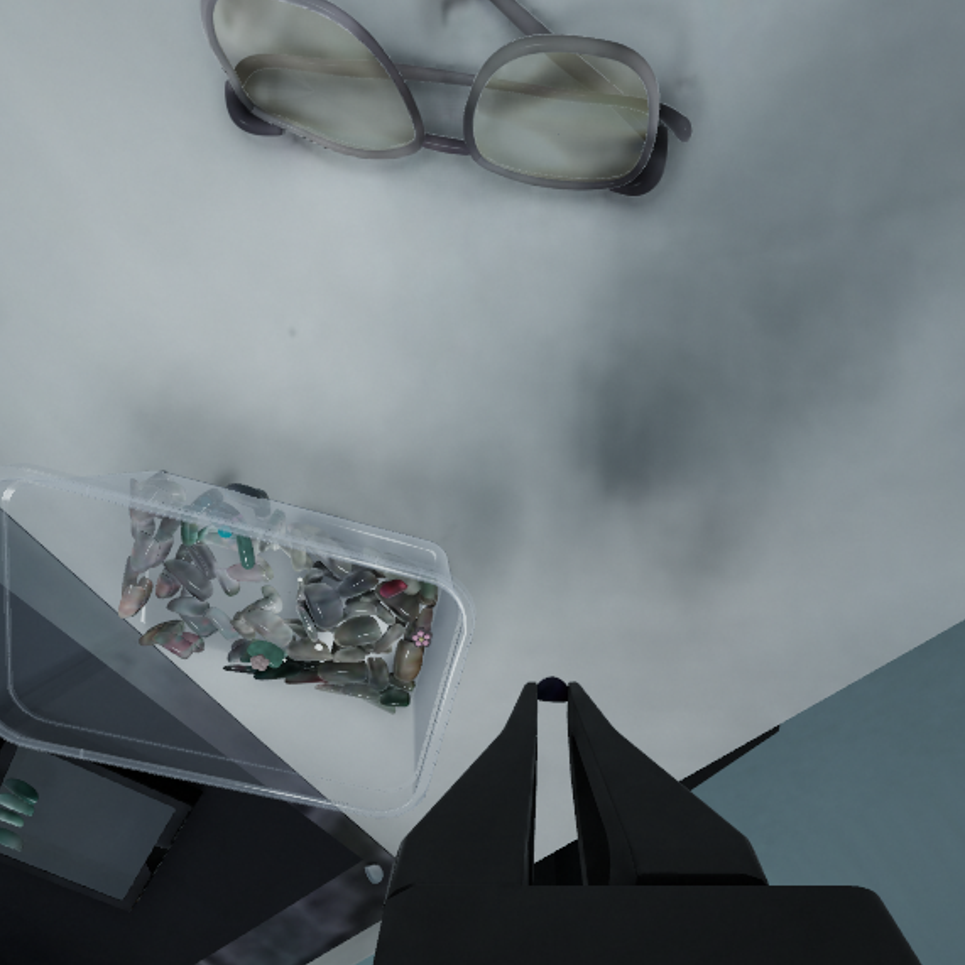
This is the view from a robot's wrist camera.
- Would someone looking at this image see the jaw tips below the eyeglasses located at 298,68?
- yes
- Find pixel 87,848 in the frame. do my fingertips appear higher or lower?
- higher
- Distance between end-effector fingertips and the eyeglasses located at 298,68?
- 0.199 m
